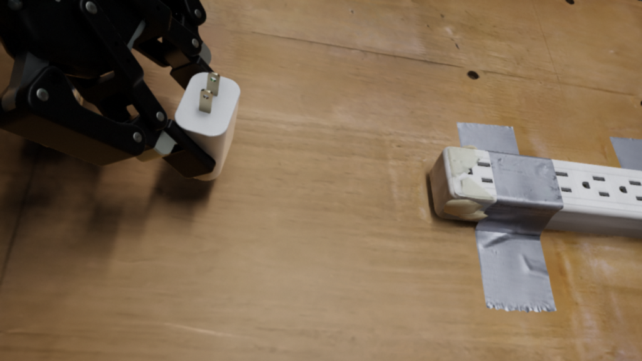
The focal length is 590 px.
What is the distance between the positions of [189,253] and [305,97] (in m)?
0.149

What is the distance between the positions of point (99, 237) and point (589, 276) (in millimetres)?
309

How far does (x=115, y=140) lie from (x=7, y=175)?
0.405ft

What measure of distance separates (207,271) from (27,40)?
6.08 inches

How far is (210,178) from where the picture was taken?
1.094ft

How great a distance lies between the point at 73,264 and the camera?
321mm

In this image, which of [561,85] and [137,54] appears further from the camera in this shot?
[561,85]

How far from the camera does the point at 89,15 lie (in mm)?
256

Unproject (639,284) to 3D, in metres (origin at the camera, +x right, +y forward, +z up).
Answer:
(0.213, 0.397, -0.070)

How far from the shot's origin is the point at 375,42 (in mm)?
478

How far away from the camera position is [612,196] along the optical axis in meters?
0.398

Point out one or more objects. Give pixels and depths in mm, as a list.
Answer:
- white charger plug adapter (219,104): 313 mm

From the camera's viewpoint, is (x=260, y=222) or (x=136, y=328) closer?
(x=136, y=328)

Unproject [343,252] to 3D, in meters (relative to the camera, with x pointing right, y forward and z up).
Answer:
(0.014, 0.362, -0.044)

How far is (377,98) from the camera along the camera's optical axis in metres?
0.443

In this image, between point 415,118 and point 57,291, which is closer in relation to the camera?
point 57,291

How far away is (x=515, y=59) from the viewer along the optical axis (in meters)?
0.505

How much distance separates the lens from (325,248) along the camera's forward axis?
0.361m
